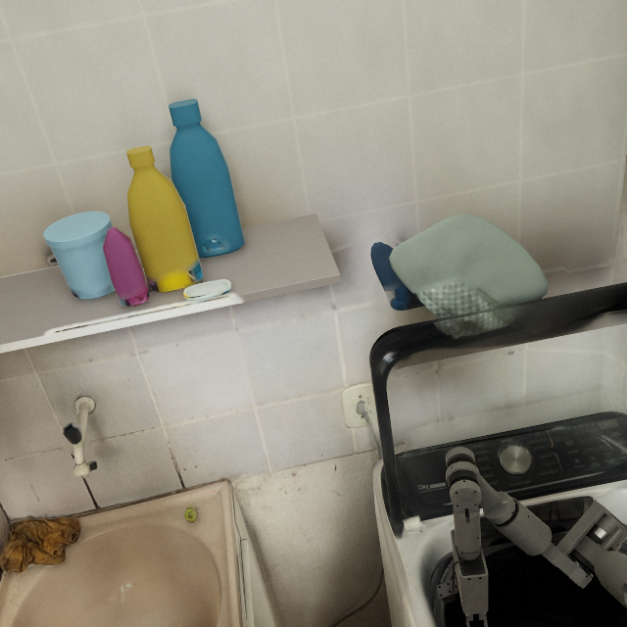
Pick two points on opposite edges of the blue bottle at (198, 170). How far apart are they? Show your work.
Actual size: about 27.1 cm
Edges: (181, 101), (220, 255)
Apparent size = sqrt((220 - 181)^2 + (255 - 101)^2) = 159 px
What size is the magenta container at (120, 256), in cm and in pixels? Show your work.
Actual size: about 13.5 cm
Edges: (111, 228), (137, 305)
Apparent size = sqrt((137 - 111)^2 + (305 - 228)^2) = 81 px
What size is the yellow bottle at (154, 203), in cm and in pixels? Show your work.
Actual size: about 24.1 cm
Edges: (139, 147), (177, 290)
Apparent size = sqrt((177 - 139)^2 + (290 - 147)^2) = 148 px
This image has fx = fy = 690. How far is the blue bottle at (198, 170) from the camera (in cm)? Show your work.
Distance = focal length * actual size / apparent size = 690 * 27.1 / 159 = 117.6 cm
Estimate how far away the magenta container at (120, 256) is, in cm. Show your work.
Distance = focal length * actual size / apparent size = 690 * 13.5 / 81 = 115.0 cm
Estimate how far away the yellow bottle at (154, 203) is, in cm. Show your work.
Distance = focal length * actual size / apparent size = 690 * 24.1 / 148 = 112.4 cm
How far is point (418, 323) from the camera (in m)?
1.176
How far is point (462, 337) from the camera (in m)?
1.186
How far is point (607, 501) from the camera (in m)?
1.387
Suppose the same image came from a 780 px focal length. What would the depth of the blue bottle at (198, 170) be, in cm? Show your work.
Distance = focal length * actual size / apparent size = 780 * 27.1 / 159 = 132.9 cm
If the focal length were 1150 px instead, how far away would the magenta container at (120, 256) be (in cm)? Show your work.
Distance = focal length * actual size / apparent size = 1150 * 13.5 / 81 = 191.7 cm
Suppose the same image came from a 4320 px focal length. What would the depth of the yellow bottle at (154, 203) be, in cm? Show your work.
Distance = focal length * actual size / apparent size = 4320 * 24.1 / 148 = 703.5 cm
